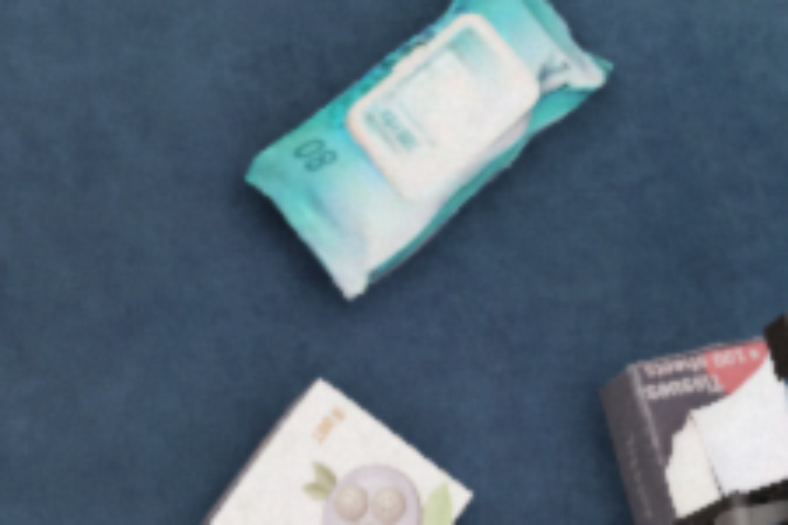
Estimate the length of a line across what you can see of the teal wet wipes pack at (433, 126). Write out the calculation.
Real span ≈ 8.6 cm
Opposite edges: (380, 63), (483, 185)
Span in pixels = √((483 - 380)² + (185 - 63)²) = 160 px
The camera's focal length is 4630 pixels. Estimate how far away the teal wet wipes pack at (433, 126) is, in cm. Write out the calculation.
Distance = focal length × real span / span in pixels = 4630 × 8.6 / 160 = 248.9 cm
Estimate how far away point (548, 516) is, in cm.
247.0
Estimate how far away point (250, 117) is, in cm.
247.8
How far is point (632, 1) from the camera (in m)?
2.602
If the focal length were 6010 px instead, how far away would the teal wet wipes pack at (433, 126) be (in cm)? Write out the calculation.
Distance = focal length × real span / span in pixels = 6010 × 8.6 / 160 = 323.0 cm
